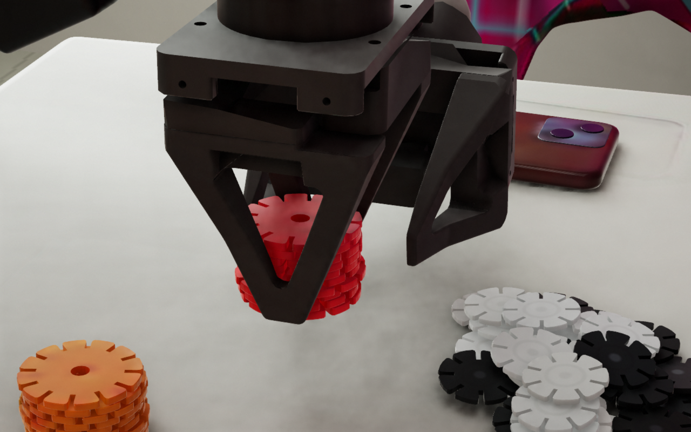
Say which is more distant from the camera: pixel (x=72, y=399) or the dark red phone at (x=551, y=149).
The dark red phone at (x=551, y=149).

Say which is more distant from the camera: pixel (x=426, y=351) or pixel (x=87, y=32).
Pixel (x=87, y=32).

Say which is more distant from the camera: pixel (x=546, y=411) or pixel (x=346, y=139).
Pixel (x=546, y=411).

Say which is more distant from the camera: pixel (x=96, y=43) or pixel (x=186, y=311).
Pixel (x=96, y=43).

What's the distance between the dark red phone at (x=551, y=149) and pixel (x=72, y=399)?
Around 34.0 centimeters.

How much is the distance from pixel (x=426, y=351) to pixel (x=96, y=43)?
Around 42.5 centimeters.

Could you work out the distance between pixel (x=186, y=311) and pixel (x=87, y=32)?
Around 173.1 centimeters.

